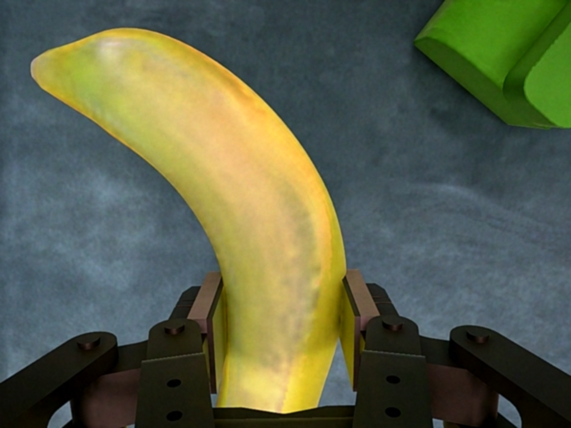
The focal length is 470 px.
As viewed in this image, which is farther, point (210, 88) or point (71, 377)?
point (210, 88)

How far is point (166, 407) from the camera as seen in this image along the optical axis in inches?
3.01

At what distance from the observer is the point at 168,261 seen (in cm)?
24.6

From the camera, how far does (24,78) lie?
0.731ft

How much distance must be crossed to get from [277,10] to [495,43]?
0.315 feet

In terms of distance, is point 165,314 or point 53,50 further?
point 165,314

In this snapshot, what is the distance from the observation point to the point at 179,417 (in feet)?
0.248

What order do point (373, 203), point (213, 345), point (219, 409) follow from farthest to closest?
1. point (373, 203)
2. point (213, 345)
3. point (219, 409)

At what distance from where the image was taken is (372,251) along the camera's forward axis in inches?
9.68

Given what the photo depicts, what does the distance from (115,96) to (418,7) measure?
6.18 inches

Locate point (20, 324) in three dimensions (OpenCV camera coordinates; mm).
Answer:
(-143, 60, 254)

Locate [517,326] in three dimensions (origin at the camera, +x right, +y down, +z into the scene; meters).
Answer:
(0.127, 0.062, 0.257)

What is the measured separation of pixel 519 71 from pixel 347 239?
110 mm

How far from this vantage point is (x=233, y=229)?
130 mm

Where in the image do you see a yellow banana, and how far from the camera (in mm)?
(206, 139), 123 mm

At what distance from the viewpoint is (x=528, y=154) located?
235 millimetres

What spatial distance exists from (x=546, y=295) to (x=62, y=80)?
25.1 cm

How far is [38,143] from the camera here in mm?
230
